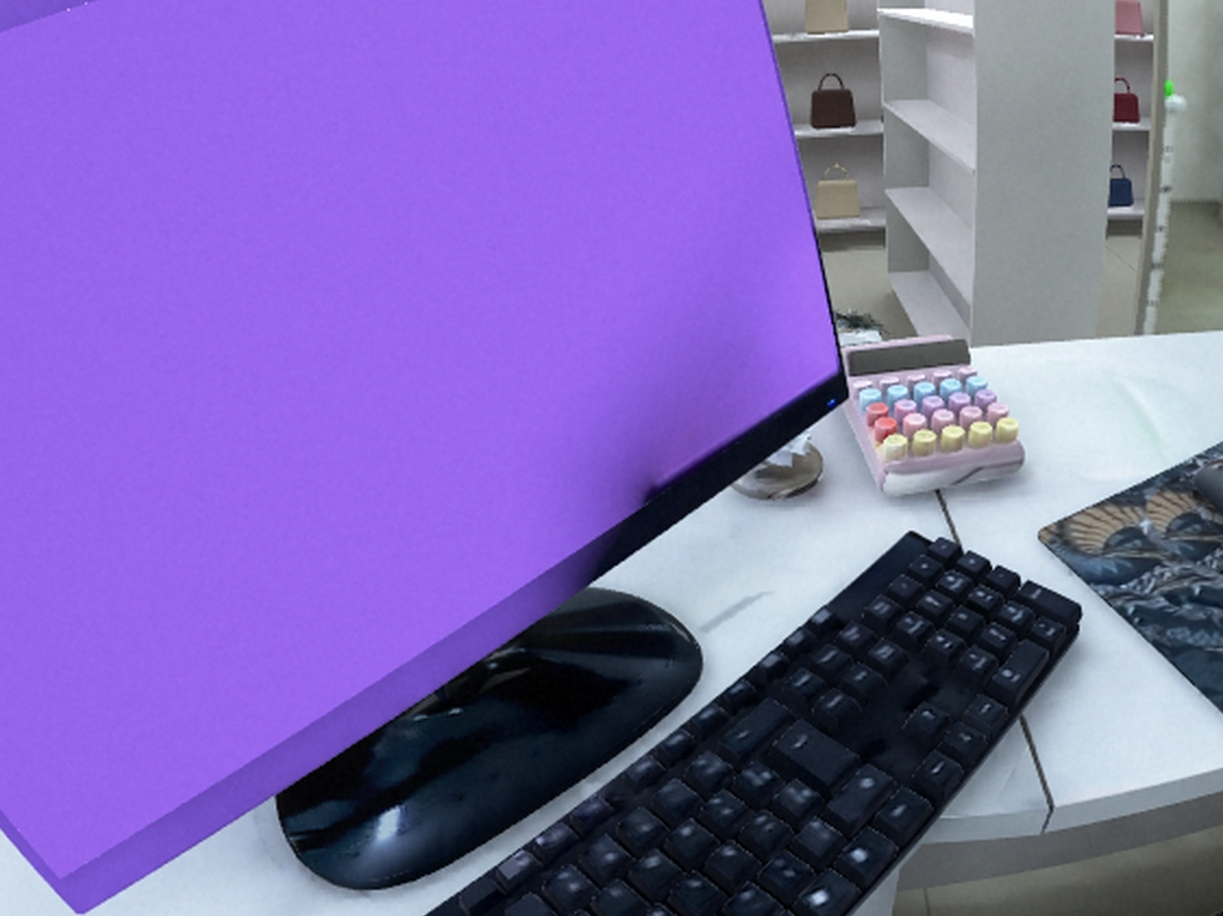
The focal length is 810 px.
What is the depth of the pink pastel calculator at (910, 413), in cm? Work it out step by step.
Real size ~ 10.8 cm
Opposite edges: (851, 424), (996, 399)
Apparent size = sqrt((996 - 851)**2 + (424 - 399)**2) = 147 px
Distance from the camera = focal length * real size / apparent size = 810 * 10.8 / 147 = 59.5 cm
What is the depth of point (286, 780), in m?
0.246
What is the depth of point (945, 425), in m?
0.544
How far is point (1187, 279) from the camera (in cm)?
146.5
